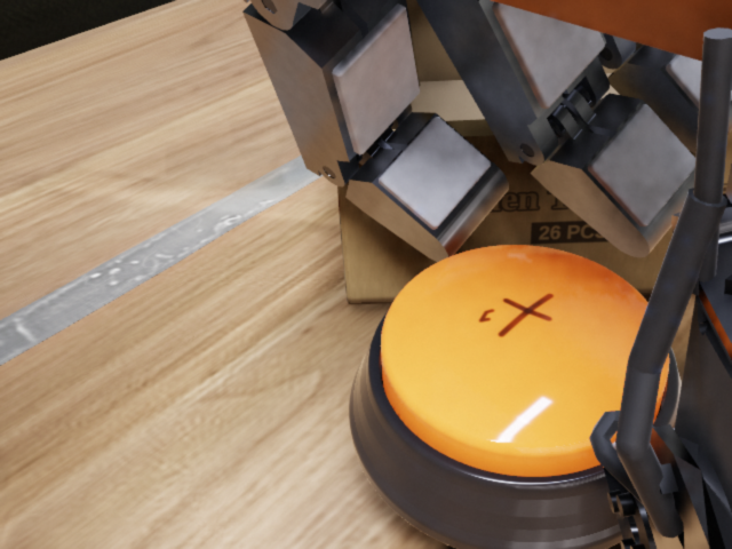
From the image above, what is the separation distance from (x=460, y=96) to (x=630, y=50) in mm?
212

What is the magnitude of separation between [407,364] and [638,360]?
0.117 meters

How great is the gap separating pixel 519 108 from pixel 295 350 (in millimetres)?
113

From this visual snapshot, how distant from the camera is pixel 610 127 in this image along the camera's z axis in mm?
249

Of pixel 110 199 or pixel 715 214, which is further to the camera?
pixel 110 199

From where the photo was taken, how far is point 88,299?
1.096 feet

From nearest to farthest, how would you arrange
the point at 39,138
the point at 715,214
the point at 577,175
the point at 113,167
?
the point at 715,214
the point at 577,175
the point at 113,167
the point at 39,138

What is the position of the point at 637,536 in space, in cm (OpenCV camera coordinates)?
(4.7, 4.6, 15.9)

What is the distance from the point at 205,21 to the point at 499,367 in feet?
1.498

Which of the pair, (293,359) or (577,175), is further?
(293,359)

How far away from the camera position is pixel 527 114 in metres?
0.239

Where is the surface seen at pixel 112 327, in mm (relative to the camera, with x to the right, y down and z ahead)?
(-89, 19, 319)

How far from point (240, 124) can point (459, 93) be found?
0.113m

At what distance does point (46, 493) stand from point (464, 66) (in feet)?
0.540

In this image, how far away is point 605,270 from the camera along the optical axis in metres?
0.239

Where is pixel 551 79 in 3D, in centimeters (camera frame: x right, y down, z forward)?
(4.8, -5.0, 23.3)

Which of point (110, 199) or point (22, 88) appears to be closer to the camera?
point (110, 199)

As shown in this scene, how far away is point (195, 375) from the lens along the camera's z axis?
0.294m

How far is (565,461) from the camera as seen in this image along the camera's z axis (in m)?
0.202

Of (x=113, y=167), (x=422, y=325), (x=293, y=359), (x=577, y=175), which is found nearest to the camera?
(x=422, y=325)

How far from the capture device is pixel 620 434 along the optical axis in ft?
0.345

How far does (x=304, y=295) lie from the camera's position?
32.8 centimetres

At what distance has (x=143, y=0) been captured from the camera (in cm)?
65.6
